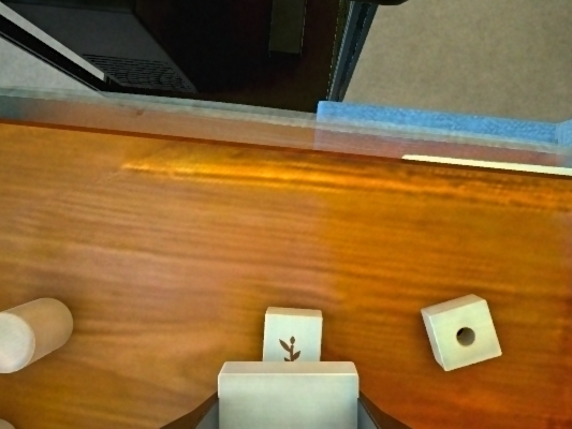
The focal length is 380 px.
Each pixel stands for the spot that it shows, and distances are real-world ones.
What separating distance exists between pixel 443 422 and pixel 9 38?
636mm

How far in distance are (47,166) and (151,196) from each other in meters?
0.060

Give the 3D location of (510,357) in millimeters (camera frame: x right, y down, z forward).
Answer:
(124, 79, 204)

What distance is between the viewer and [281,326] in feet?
0.638

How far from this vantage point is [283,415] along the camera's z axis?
0.164 metres

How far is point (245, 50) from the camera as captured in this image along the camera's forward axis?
727 mm

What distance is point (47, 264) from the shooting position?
0.215 m

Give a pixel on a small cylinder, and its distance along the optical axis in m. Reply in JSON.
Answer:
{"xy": [49, 321], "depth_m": 0.197}

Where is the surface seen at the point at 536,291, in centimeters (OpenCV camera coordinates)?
(13.8, 4.2, 20.3)

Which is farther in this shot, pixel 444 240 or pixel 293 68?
pixel 293 68

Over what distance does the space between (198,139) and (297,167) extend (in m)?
0.058

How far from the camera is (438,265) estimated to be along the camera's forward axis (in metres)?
0.205

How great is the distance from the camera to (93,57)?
0.593 metres

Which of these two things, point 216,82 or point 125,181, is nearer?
point 125,181

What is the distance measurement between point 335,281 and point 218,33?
66.6 cm

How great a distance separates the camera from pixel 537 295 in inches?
8.00

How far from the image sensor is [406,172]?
20.6 centimetres

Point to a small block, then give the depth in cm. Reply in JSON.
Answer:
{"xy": [458, 314], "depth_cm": 19.0}
